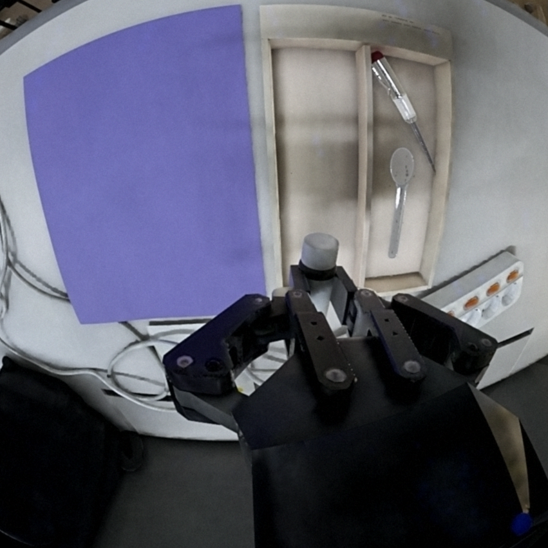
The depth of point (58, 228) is 24.2 centimeters.
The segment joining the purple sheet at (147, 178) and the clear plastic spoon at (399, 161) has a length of 24.6 centimeters.
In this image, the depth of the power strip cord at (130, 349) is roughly 31.8 centimeters.
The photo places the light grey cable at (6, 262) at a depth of 23.6 centimeters.
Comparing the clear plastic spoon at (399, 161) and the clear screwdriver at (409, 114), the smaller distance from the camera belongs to the clear screwdriver.
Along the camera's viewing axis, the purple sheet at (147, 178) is 22.6 centimeters out.
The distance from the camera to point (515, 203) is 25.3 centimeters.
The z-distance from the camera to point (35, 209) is 23.0 centimeters.
